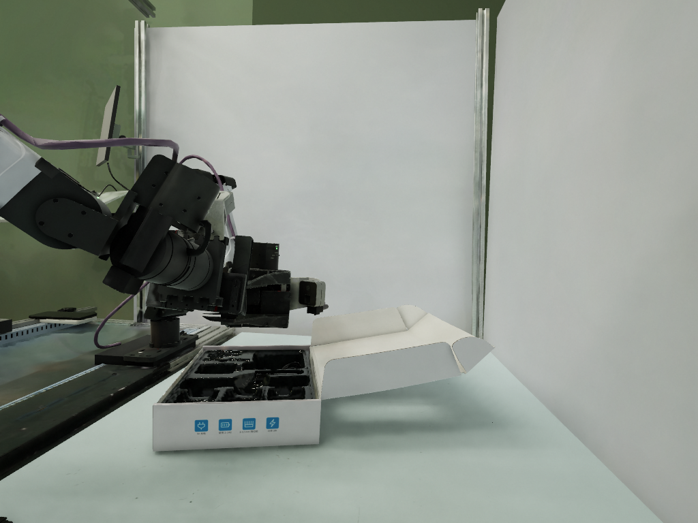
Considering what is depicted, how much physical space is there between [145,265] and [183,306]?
11.9 centimetres

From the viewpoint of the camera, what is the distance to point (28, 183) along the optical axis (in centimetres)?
31.4

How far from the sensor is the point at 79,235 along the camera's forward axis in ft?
1.064

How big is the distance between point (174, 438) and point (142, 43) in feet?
3.922

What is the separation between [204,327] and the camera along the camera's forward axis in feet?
3.783

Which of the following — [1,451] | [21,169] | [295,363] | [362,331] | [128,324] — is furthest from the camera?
[128,324]

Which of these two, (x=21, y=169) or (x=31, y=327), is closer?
(x=21, y=169)

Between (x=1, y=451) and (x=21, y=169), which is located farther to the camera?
(x=1, y=451)

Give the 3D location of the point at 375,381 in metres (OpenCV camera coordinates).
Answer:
(0.036, 0.166, 0.516)

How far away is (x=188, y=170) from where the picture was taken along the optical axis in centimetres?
36.8

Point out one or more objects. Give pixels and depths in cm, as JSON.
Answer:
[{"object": "white cardboard box", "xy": [375, 335], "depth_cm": 78.3}, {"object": "black phone", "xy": [90, 314], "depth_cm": 107.9}]

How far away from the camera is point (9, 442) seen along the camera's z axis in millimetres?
480

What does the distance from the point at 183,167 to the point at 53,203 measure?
110 millimetres

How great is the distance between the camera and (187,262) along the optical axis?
1.312ft

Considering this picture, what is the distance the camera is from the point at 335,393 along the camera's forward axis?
0.509m

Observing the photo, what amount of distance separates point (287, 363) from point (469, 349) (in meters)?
0.371

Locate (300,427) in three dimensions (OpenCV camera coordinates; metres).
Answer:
(-0.065, 0.221, 0.499)

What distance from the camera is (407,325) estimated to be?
799 mm
